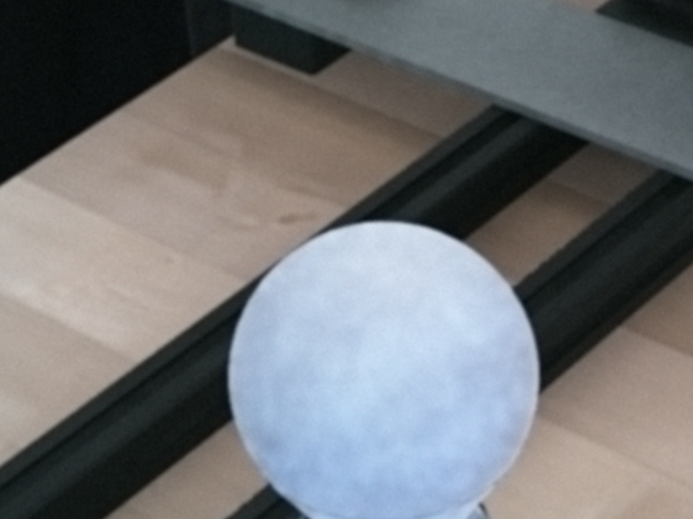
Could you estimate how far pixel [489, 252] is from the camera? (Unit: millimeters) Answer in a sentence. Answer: I'd estimate 790 millimetres.
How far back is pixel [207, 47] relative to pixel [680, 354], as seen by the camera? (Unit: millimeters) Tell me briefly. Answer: 184 millimetres, approximately.
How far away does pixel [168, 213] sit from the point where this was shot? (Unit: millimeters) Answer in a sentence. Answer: Pixel [168, 213] sits about 815 millimetres away.
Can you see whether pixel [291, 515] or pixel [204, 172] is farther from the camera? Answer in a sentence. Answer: That would be pixel [204, 172].
